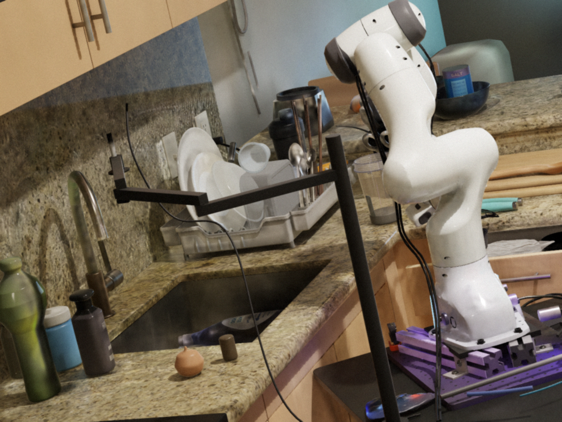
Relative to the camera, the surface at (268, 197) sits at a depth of 2.99 m.
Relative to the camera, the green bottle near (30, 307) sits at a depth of 3.29 m.
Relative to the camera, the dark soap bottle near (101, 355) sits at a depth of 3.41 m.
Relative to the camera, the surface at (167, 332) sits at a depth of 3.94 m.
